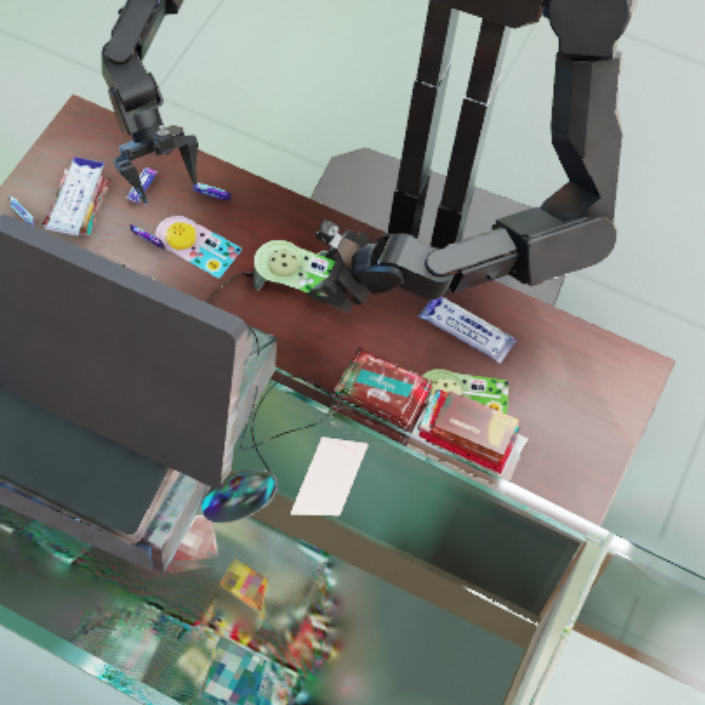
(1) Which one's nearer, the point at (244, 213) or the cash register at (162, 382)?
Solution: the cash register at (162, 382)
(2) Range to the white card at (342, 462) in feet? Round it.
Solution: approximately 7 feet
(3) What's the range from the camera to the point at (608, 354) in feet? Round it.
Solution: approximately 8 feet
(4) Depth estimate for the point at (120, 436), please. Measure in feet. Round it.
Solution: approximately 6 feet
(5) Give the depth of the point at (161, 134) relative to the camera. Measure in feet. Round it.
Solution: approximately 7 feet
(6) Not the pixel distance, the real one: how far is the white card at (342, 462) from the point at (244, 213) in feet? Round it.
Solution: approximately 2 feet
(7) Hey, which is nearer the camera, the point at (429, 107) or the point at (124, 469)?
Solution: the point at (124, 469)
